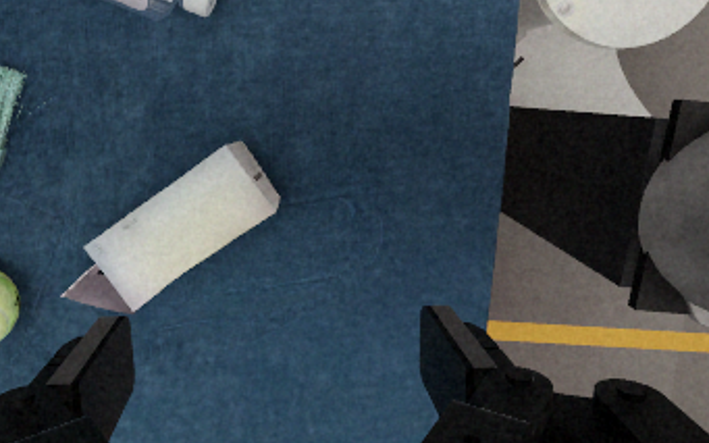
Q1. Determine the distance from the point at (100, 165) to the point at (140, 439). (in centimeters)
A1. Around 24.5 cm.

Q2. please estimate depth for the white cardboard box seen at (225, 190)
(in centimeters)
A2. Around 37.6 cm.

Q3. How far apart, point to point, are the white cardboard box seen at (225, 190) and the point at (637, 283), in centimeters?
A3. Around 34.3 cm.

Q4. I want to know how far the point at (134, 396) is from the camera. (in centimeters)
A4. Around 47.0 cm.

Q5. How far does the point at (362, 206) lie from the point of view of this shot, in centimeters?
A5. Around 44.9 cm.

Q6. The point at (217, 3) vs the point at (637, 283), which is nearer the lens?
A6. The point at (217, 3).

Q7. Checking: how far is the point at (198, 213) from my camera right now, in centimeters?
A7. Around 37.8 cm.

